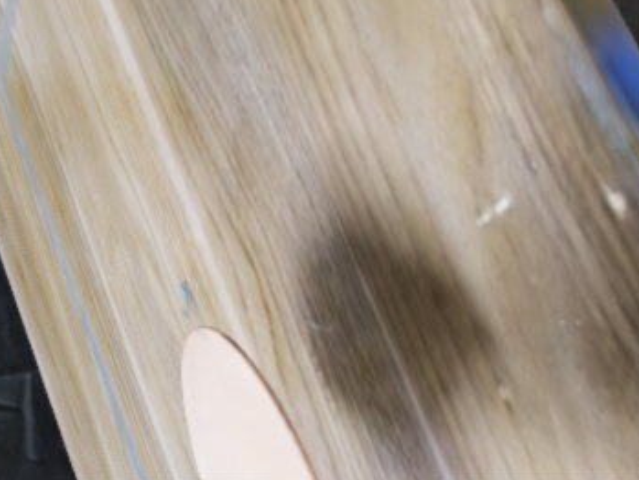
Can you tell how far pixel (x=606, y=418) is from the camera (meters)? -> 0.161 meters
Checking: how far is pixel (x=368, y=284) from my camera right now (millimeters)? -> 228 millimeters
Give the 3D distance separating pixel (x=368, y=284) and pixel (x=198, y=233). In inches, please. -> 5.1 inches
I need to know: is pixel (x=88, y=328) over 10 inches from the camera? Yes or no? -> Yes
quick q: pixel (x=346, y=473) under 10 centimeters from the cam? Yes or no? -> No
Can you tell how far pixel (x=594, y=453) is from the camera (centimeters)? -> 16.7 centimeters
